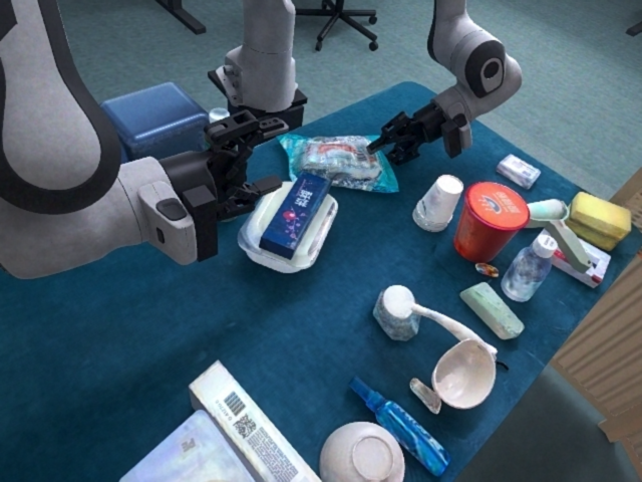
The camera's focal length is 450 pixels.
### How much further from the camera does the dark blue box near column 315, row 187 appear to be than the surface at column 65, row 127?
45.3 centimeters

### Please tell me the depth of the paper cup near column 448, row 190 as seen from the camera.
83.8 centimeters

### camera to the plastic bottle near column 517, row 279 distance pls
78.8 centimeters

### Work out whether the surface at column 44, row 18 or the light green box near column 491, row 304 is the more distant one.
the light green box near column 491, row 304

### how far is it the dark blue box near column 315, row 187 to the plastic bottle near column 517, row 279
39.2 centimeters

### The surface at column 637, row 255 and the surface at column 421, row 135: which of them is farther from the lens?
the surface at column 637, row 255

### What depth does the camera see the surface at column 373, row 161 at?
94.8 centimeters

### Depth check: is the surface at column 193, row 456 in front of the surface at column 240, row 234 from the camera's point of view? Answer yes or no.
yes

